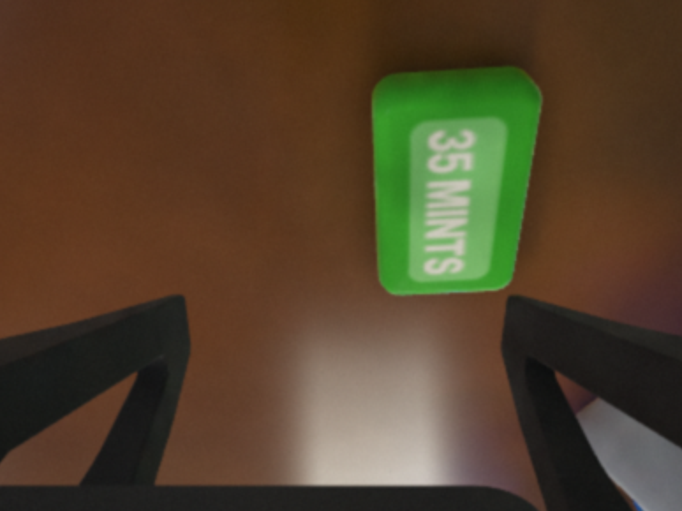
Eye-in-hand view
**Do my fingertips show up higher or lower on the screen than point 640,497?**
higher

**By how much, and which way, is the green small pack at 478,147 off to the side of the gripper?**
4 cm right

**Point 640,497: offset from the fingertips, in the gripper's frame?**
12 cm right; 12 cm down; 6 cm forward

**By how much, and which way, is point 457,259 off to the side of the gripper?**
4 cm right

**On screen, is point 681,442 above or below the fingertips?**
below

